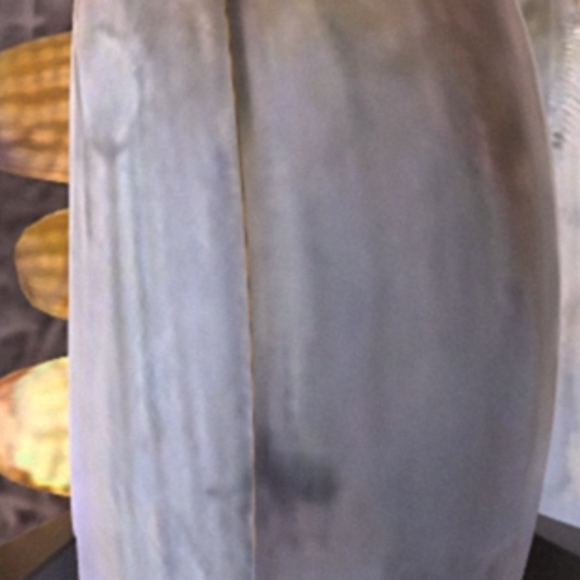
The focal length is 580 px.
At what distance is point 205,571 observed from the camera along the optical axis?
60 mm

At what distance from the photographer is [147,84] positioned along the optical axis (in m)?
0.06

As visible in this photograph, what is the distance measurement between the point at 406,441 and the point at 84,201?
0.05 metres

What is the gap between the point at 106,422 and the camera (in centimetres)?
6.8

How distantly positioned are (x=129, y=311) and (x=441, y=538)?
0.04 meters

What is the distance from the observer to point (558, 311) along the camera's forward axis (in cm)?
7.5

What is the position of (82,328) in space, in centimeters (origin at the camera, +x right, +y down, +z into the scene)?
(-2.7, 0.5, 7.2)

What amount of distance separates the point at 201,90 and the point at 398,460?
45mm

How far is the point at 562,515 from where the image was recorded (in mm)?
110

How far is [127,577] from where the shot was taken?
66mm

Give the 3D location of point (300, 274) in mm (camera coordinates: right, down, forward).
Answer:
(1, -2, 59)

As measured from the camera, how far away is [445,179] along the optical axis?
60 mm

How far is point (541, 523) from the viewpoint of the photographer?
0.08 metres

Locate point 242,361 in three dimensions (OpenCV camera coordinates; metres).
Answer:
(-0.005, 0.008, 0.061)

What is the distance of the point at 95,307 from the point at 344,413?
3.4cm

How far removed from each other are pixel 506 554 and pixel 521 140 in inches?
1.98

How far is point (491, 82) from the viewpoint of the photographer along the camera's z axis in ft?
0.21
